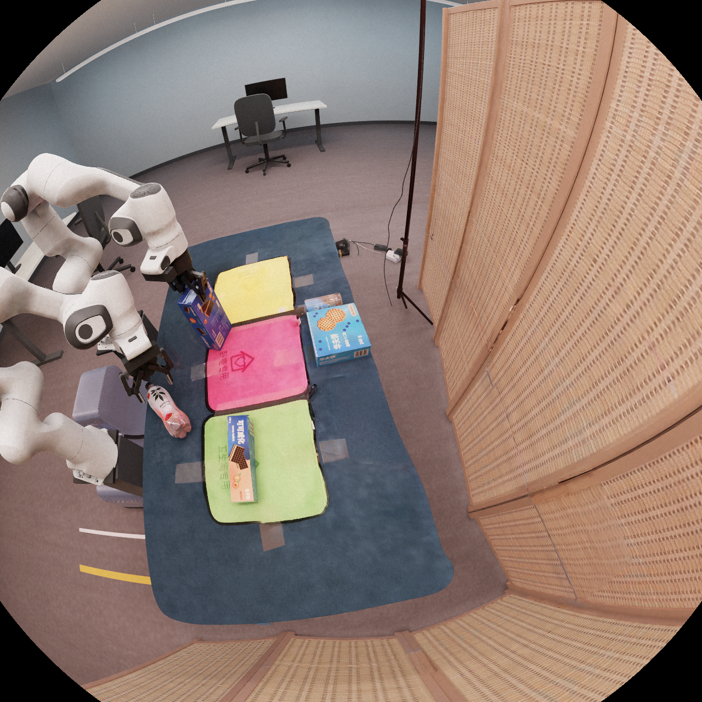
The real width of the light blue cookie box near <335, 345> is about 15.0 cm.
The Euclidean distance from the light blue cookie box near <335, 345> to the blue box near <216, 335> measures 35.9 cm.
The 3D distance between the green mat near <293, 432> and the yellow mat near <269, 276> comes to 59.3 cm.
